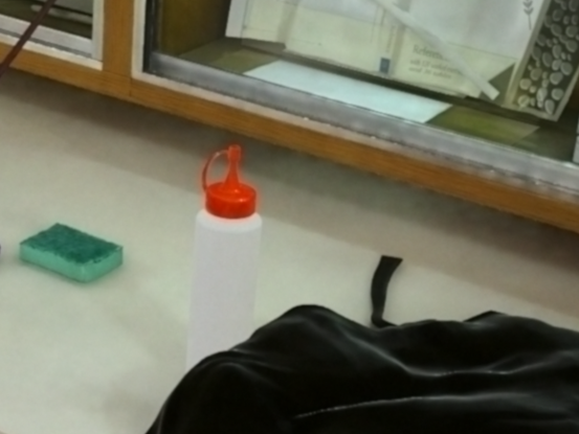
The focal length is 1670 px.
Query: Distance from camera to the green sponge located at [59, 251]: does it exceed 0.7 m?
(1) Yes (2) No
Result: 1
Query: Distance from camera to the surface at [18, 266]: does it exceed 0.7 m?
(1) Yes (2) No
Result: 1
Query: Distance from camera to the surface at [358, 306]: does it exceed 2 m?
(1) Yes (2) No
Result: 2
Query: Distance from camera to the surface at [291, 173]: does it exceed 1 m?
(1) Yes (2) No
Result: 1
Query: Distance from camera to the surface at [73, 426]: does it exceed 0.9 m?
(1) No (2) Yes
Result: 2
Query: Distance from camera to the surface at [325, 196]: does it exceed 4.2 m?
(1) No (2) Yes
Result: 1
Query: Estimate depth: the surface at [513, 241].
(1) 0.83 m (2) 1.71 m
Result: 2
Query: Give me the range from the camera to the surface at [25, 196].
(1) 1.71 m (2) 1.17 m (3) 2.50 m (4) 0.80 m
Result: 1
